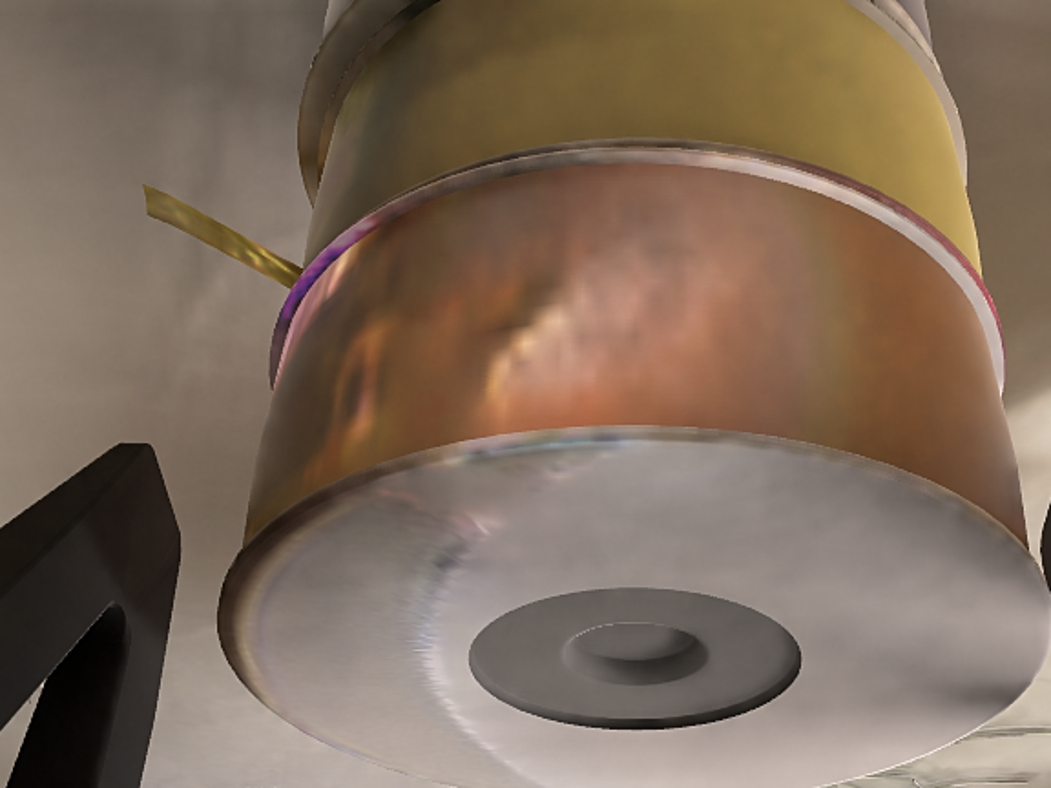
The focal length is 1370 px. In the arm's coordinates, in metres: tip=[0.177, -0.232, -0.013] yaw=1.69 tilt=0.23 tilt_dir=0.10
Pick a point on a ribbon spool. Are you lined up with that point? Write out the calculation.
Ribbon spool: at (338, 37)
Spot straight below the gripper: (611, 425)
Error right in the image ≈ -0.026 m
Error up in the image ≈ 0.024 m
Image right, in the arm's axes = (cos(yaw), sin(yaw)) = (cos(1.69), sin(1.69)) = (-0.119, 0.993)
Image up, in the arm's axes = (-sin(yaw), cos(yaw)) = (-0.993, -0.119)
Move = error right × image right + error up × image up = -0.026 × (-0.119, 0.993) + 0.024 × (-0.993, -0.119) = (-0.021, -0.029) m
New position = tip + move = (0.177, -0.232) + (-0.021, -0.029) = (0.156, -0.261) m
Length of the move = √((-0.021)² + (-0.029)²) = 0.036 m
Lined up (within 0.02 m)? 0.036 ≥ 0.02, so no
